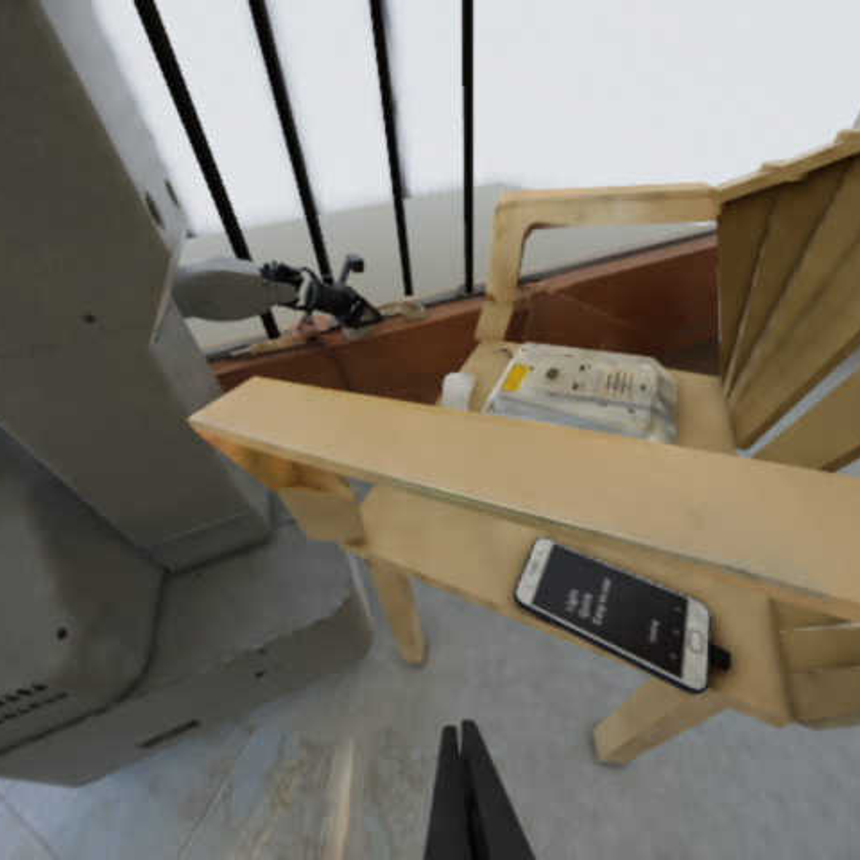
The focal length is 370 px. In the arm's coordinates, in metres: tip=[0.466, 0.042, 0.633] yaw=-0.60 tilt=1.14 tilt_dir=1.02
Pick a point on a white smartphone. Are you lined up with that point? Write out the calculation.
White smartphone: at (592, 613)
Where the gripper would land if it went straight down: (469, 824)
Gap right in the picture: about 0.114 m
Gap up in the picture: about 0.111 m
Picture right, in the arm's axes = (cos(yaw), sin(yaw)) = (cos(-0.60), sin(-0.60)) = (0.825, -0.565)
Picture up, in the arm's axes = (-sin(yaw), cos(yaw)) = (0.565, 0.825)
Move = gap right * picture right + gap up * picture up = 0.114 * (0.825, -0.565) + 0.111 * (0.565, 0.825) = (0.157, 0.027) m
Target = tip + move = (0.466, 0.042) + (0.157, 0.027) = (0.623, 0.069) m
Distance to move = sqrt(0.157^2 + 0.027^2) = 0.159 m
Lined up (within 0.02 m)? 0.159 >= 0.02, so no
